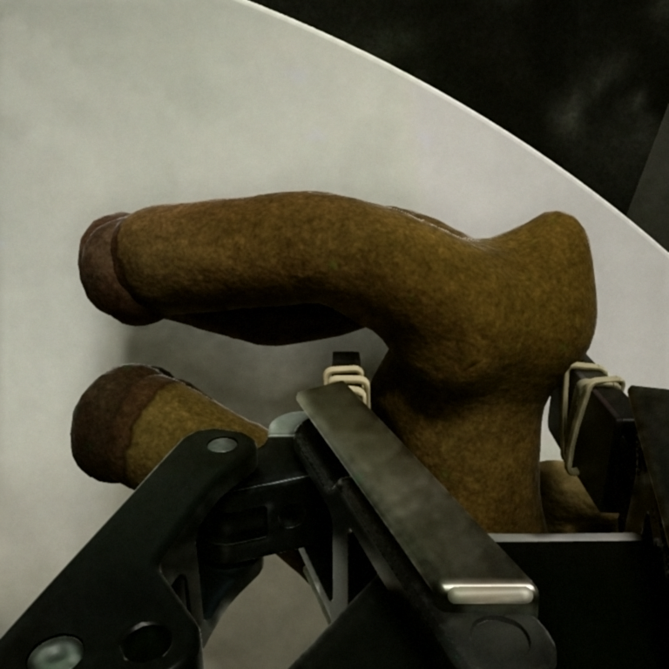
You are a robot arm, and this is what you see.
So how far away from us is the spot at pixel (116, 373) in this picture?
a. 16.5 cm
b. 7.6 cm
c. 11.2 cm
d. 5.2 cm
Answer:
a.
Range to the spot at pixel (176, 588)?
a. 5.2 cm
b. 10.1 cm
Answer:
b.
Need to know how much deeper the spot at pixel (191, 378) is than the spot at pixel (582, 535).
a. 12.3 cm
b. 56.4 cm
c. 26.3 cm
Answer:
a.
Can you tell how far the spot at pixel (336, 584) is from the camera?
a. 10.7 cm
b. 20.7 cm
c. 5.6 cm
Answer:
a.
